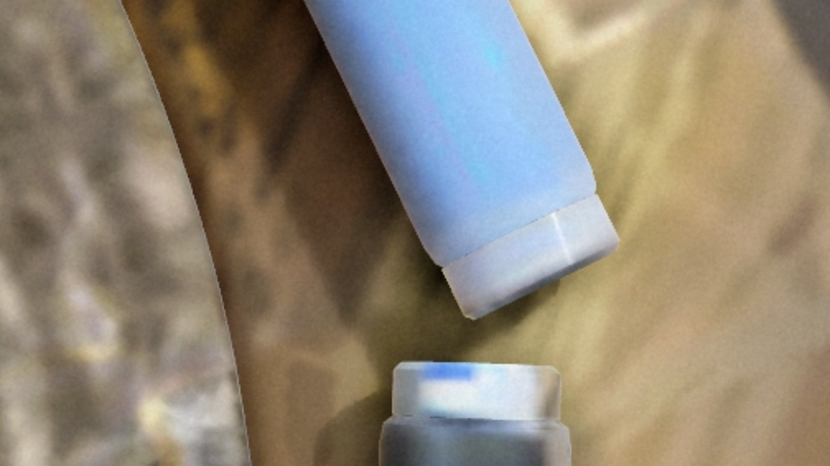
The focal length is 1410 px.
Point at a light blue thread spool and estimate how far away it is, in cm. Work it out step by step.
Position in the image: (450, 117)
Endpoints: (363, 123), (529, 42)
Size in pixels = sqrt((529 - 363)**2 + (123 - 42)**2) = 185 px
Real size ~ 1.6 cm
Distance = focal length * real size / size in pixels = 1410 * 1.6 / 185 = 12.2 cm
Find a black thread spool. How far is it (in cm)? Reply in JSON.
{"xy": [508, 456], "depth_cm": 11.8}
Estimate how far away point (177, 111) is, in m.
0.137
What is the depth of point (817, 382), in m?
0.137
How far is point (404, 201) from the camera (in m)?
0.127
